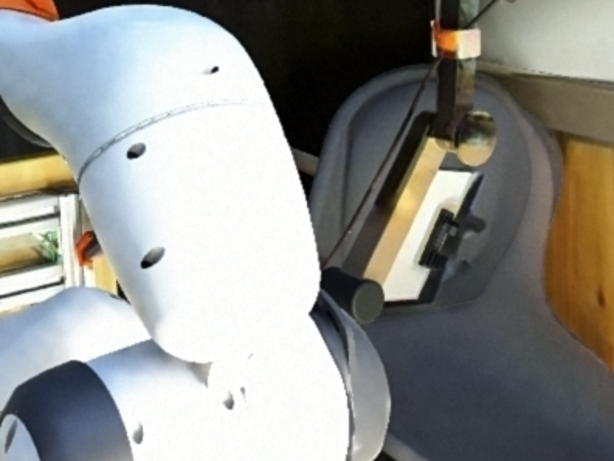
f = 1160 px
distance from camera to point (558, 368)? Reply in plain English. It's roughly 2.33 m from the lens.
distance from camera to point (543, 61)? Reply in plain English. It's roughly 2.48 m from the lens.
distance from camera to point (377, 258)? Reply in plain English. It's roughly 0.89 m from the lens.
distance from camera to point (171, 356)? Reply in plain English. It's roughly 0.61 m from the lens.
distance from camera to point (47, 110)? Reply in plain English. It's roughly 0.61 m from the lens.
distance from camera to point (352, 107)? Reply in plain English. It's roughly 2.03 m from the lens.
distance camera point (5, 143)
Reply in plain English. Close to 2.15 m.
